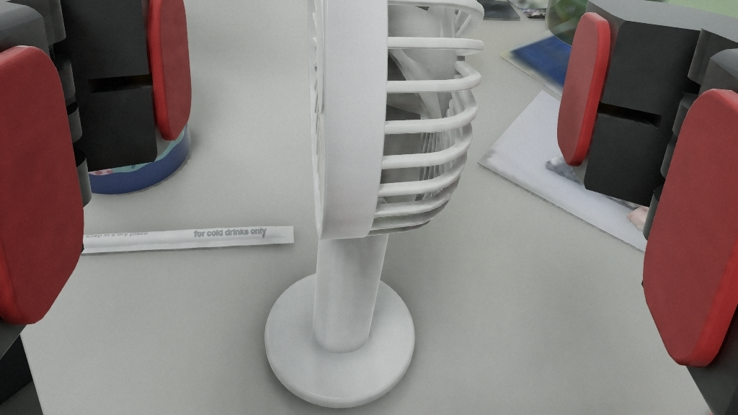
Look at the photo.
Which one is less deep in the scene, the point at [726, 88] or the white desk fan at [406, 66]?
point at [726, 88]

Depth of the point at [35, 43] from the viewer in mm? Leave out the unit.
84

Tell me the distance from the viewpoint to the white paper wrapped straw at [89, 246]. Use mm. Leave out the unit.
317

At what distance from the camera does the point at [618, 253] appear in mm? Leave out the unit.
340

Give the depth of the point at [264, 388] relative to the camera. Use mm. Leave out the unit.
273

